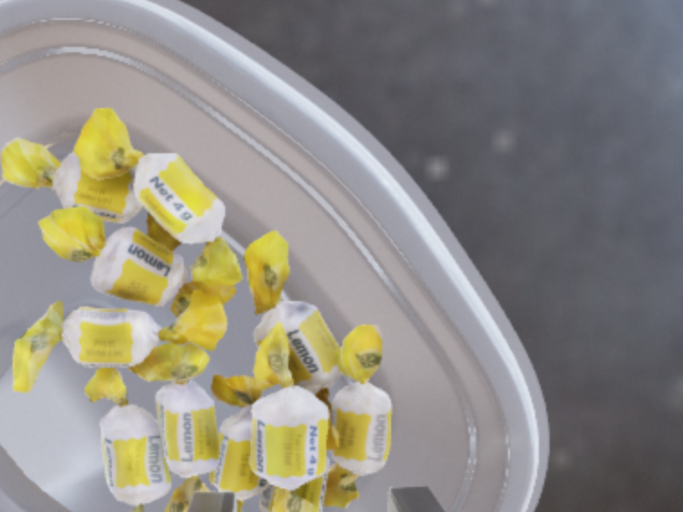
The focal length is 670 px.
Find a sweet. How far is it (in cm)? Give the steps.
Location: (292, 440)
Edge pixels: (252, 435), (325, 439)
Apparent span = √((325 - 252)² + (439 - 435)²) = 73 px
Physical span ≈ 1.7 cm
Distance = focal length × physical span / apparent span = 670 × 1.7 / 73 = 15.6 cm
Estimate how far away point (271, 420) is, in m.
0.149
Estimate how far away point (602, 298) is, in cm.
19.2
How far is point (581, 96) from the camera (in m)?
0.198
